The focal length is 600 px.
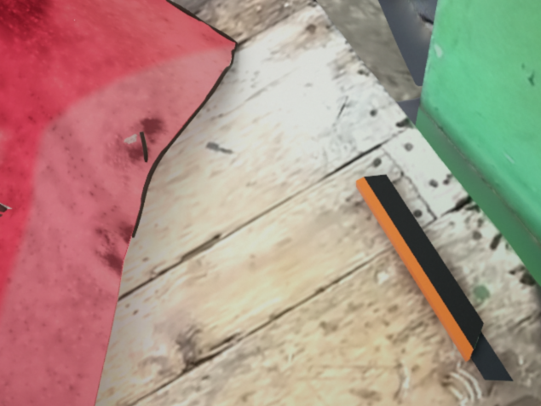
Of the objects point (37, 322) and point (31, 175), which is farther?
point (31, 175)

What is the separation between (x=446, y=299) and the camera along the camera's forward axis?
37.2 centimetres

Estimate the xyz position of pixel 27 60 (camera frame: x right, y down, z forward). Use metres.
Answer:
(-0.158, -0.093, 0.389)

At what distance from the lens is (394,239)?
0.391 meters

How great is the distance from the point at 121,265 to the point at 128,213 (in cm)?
3.4

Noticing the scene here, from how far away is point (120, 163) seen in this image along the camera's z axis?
0.383 metres

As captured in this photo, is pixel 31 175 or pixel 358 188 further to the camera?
pixel 358 188

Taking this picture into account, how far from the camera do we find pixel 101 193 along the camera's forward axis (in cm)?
37.4

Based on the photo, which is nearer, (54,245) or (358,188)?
(54,245)

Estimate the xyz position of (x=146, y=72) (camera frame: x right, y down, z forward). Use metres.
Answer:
(-0.086, -0.090, 0.413)

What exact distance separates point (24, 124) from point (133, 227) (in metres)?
0.099

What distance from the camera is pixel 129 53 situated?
16.35 inches

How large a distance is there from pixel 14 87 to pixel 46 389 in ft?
0.625

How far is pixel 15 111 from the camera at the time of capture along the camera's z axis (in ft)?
1.264

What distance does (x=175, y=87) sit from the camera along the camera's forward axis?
41.6 cm

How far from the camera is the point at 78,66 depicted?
39.7 cm

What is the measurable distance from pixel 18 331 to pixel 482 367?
275 mm
